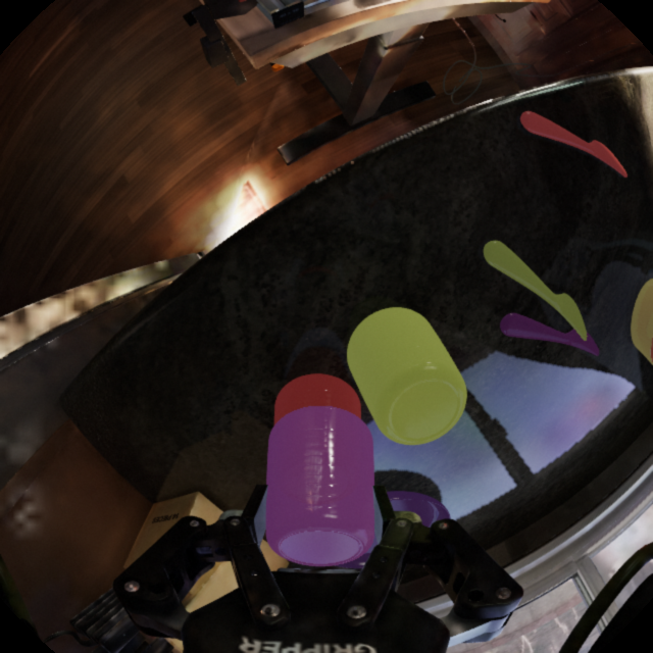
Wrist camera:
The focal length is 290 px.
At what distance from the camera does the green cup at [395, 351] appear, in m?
0.168 metres
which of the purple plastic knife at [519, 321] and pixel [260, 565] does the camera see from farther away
the purple plastic knife at [519, 321]
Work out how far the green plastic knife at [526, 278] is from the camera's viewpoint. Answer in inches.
8.1 inches
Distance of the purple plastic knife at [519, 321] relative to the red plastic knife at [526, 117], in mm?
182 millimetres
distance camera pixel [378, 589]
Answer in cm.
6.6 centimetres
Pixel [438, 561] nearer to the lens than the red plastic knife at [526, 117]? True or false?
true
